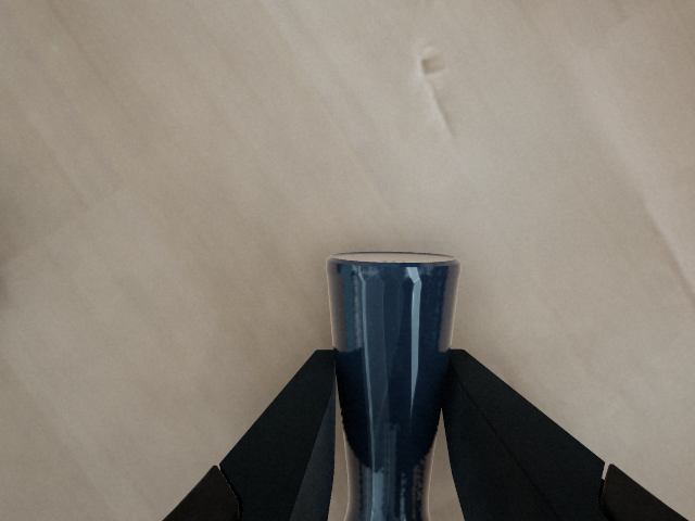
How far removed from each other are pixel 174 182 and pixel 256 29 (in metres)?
0.04

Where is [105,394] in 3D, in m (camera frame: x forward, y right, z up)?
(0.113, -0.055, -0.031)

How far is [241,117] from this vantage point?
10.9cm

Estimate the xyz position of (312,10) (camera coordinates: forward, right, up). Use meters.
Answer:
(0.108, -0.008, 0.055)

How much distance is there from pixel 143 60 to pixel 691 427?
0.494ft

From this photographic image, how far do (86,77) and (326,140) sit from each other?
5.4 centimetres

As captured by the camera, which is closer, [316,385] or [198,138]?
[316,385]

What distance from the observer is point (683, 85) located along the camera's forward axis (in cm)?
11.1

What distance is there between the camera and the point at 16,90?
10.8 centimetres

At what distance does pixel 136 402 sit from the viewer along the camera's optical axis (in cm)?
11.3

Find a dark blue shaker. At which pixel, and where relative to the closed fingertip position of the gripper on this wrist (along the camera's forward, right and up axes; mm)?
(378, 337), offset (-17, -3, 10)

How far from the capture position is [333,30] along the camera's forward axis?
10.8 cm

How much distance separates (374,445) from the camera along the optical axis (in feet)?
0.25

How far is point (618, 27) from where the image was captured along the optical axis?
10.9 cm

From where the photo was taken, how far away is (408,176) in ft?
0.36

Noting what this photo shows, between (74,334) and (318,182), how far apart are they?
0.07 meters

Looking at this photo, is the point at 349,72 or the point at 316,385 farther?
the point at 349,72
